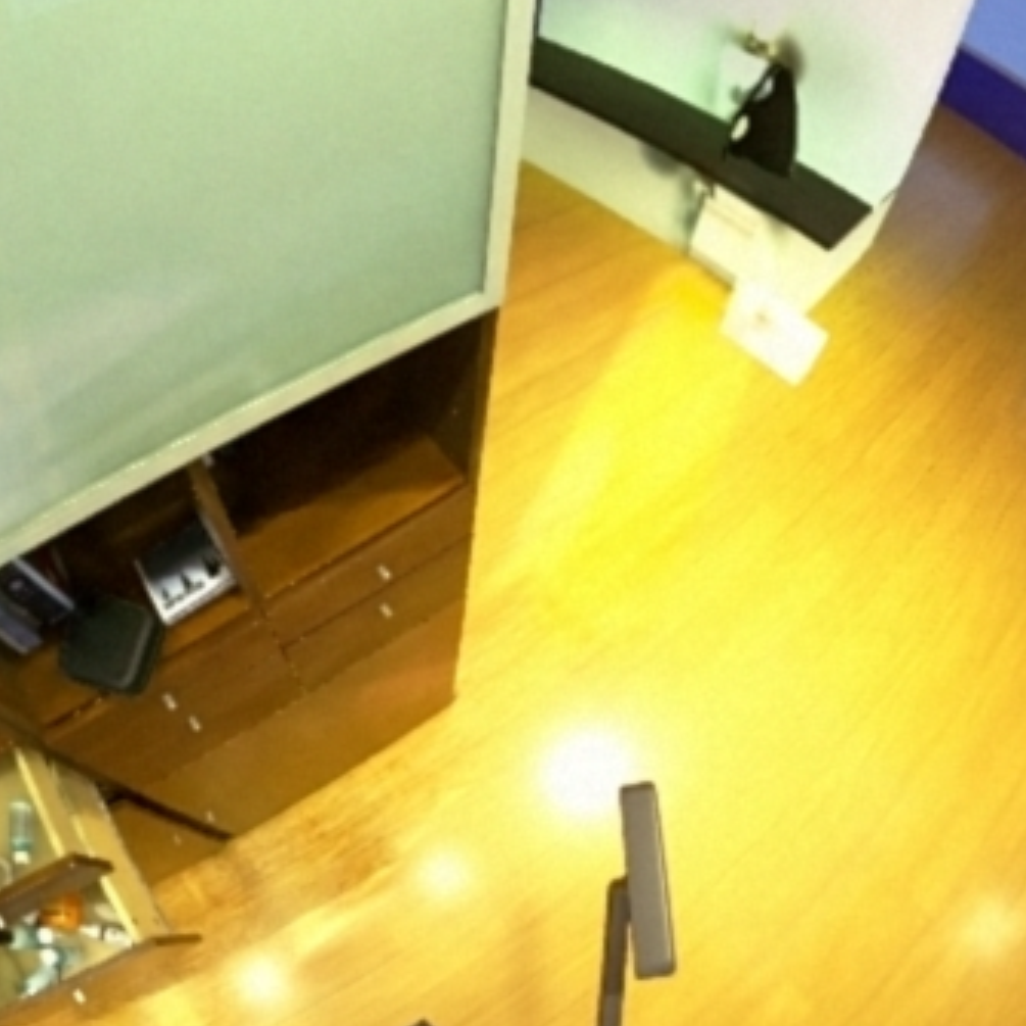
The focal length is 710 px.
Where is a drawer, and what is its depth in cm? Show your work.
Pixel: (375, 632)
Endpoints: (293, 670), (471, 563)
Size in pixels = √((471 − 293)² + (670 − 563)²) = 208 px
True size ≈ 34.8 cm
Distance = focal length × true size ÷ size in pixels = 710 × 34.8 ÷ 208 = 118.8 cm
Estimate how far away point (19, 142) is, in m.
0.33
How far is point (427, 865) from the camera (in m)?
1.61
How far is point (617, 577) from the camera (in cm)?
212.2
